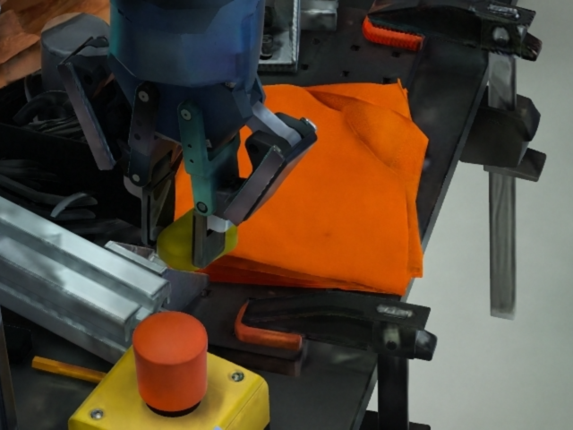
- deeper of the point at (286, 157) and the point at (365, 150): the point at (365, 150)
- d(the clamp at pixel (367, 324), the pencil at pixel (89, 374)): 0.15 m
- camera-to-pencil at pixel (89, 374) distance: 1.49 m
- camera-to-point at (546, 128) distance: 2.79 m
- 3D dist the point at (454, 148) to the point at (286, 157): 0.31 m
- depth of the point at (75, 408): 1.48 m
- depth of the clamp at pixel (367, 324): 1.47 m
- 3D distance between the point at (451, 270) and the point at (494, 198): 0.90 m
